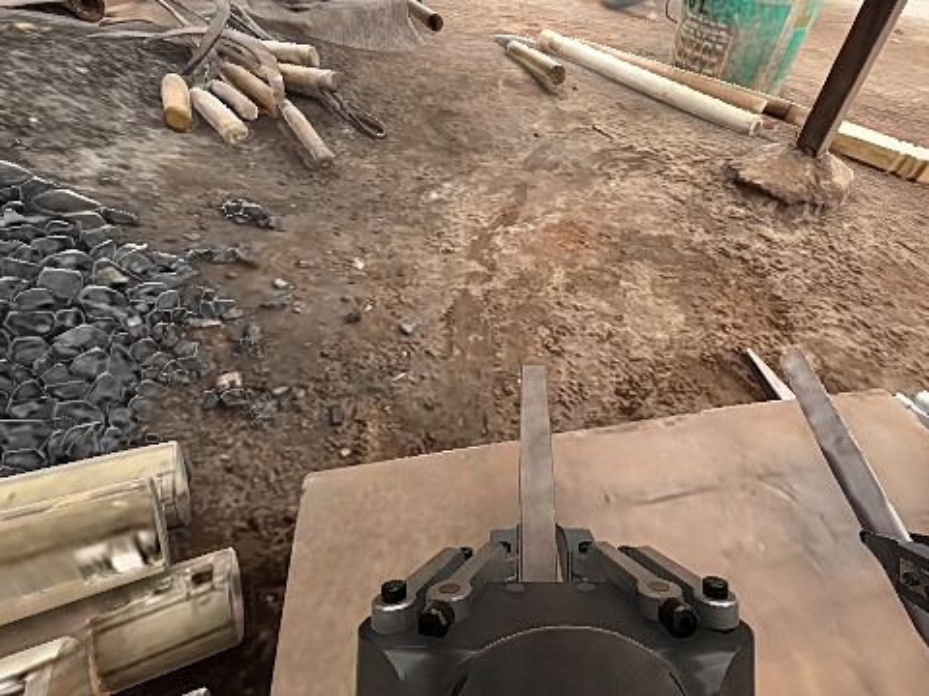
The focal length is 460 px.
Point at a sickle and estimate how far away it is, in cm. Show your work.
Location: (329, 80)
Endpoints: (280, 74), (338, 82)
Span in the image = √((338 - 280)² + (82 - 74)²) = 59 px
Real span ≈ 9.4 cm
Depth = focal length · real span / span in the image = 460 · 9.4 / 59 = 73.3 cm
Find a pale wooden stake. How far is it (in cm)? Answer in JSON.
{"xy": [877, 153], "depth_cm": 90.4}
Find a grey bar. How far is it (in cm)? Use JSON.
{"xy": [535, 551], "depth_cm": 20.3}
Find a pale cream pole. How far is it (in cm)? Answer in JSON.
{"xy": [566, 45], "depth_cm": 128.9}
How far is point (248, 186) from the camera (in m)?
0.685
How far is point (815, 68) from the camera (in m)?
1.507
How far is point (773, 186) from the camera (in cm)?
71.7
